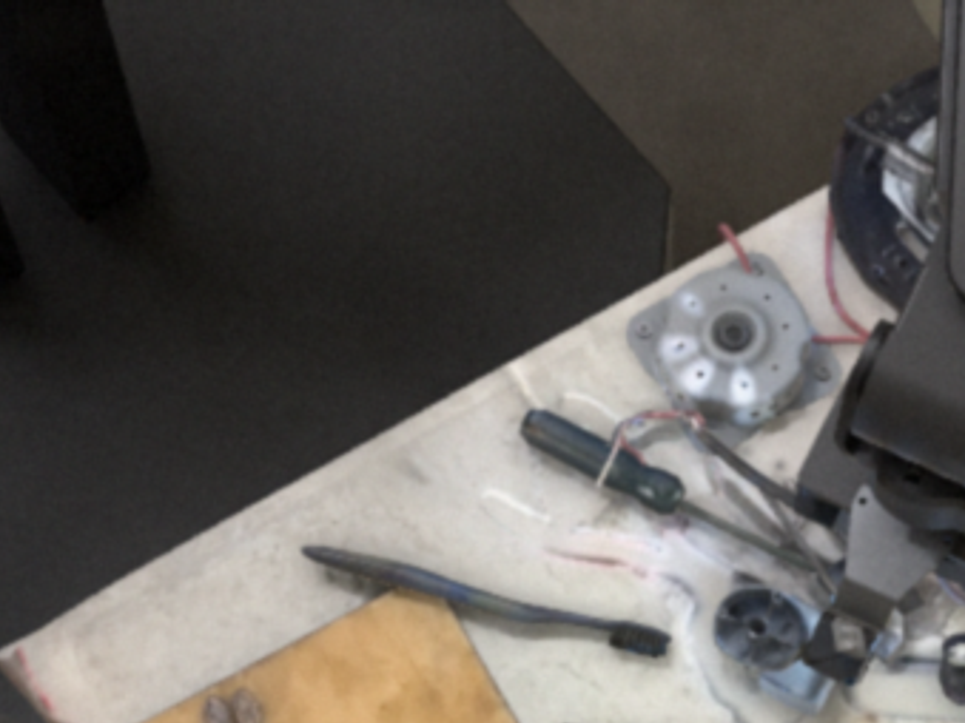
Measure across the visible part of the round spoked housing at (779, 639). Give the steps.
Physical size ≈ 4.4 cm
Opposite edges: (760, 678), (800, 598)
Apparent size = √((800 − 760)² + (678 − 598)²) = 89 px
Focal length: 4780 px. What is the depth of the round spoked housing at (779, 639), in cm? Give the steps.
Distance = focal length × physical size ÷ apparent size = 4780 × 4.4 ÷ 89 = 236.3 cm
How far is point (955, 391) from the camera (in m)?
1.947
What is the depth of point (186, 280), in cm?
280.6
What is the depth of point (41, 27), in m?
2.559
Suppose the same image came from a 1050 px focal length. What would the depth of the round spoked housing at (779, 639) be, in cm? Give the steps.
Distance = focal length × physical size ÷ apparent size = 1050 × 4.4 ÷ 89 = 51.9 cm
